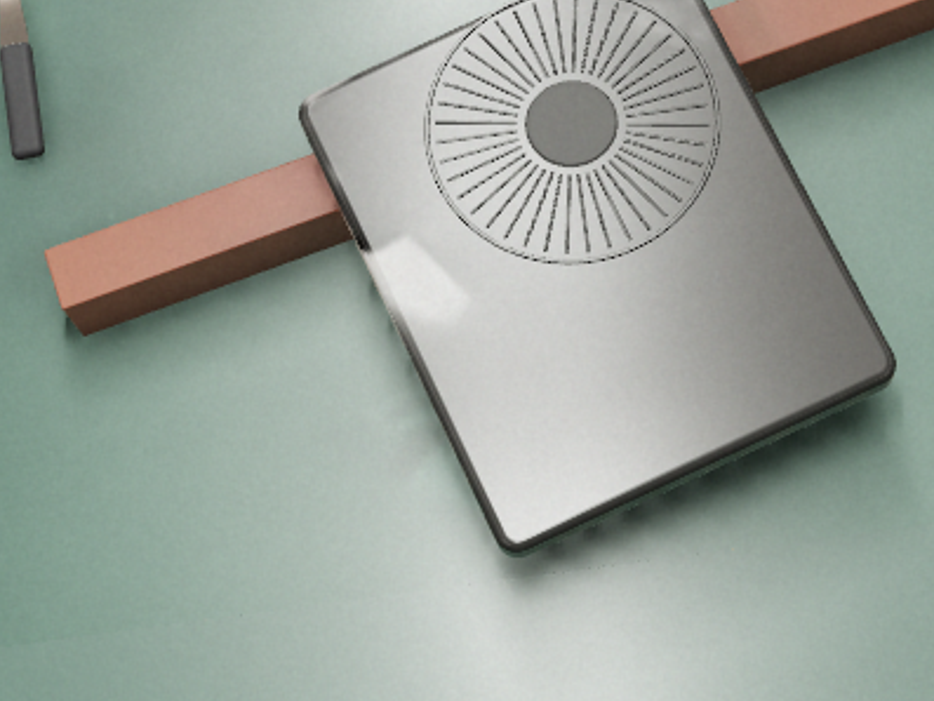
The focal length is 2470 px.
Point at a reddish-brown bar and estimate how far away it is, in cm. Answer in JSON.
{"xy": [111, 269], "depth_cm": 91.7}
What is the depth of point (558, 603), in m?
0.903
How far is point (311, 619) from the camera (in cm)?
91.0
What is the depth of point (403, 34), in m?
0.973
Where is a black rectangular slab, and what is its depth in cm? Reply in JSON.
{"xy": [612, 330], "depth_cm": 87.5}
